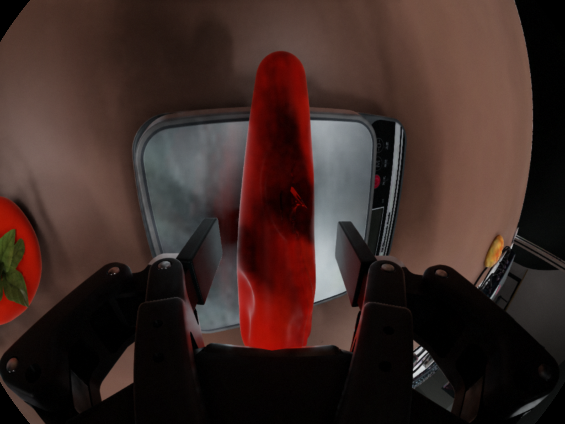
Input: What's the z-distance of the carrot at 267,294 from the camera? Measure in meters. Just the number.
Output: 0.096
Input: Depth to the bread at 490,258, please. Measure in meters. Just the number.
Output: 0.420
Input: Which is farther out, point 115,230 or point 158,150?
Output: point 115,230
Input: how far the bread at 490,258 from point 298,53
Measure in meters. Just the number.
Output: 0.662
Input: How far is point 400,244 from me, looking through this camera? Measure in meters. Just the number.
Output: 0.244
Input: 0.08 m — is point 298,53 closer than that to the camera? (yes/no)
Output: No.
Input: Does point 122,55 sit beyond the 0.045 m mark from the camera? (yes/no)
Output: Yes.
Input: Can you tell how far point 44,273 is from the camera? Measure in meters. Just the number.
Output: 0.114
